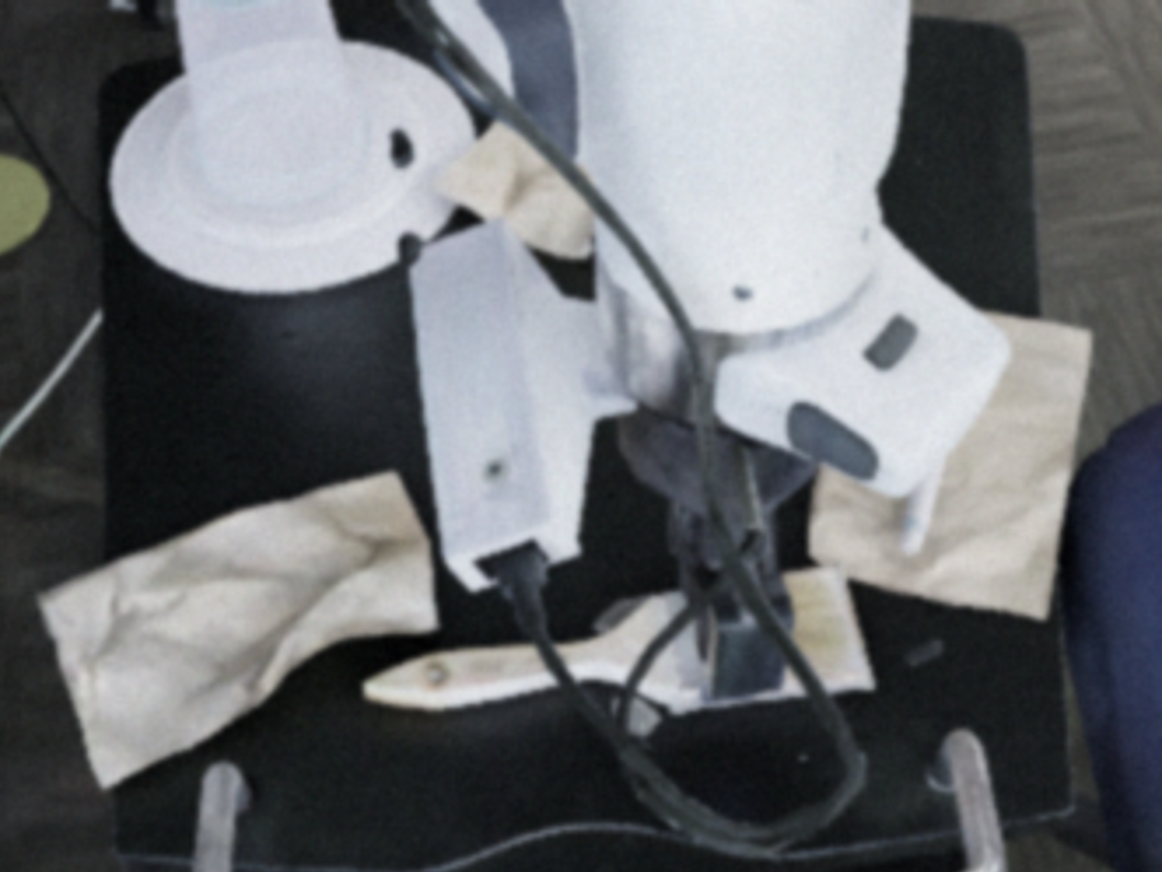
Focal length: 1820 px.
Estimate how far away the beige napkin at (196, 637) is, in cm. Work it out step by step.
Real span ≈ 16.2 cm
Endpoints: (70, 690), (430, 540)
Span in the image = √((430 − 70)² + (690 − 540)²) = 390 px
Distance = focal length × real span ÷ span in the image = 1820 × 16.2 ÷ 390 = 75.6 cm
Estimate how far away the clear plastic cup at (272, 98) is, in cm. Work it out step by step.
Real span ≈ 8.0 cm
Endpoints: (189, 108), (352, 89)
Span in the image = √((352 − 189)² + (108 − 89)²) = 164 px
Distance = focal length × real span ÷ span in the image = 1820 × 8.0 ÷ 164 = 88.8 cm
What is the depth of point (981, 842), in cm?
62.9
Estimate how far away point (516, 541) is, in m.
0.55
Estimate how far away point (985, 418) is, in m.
0.83
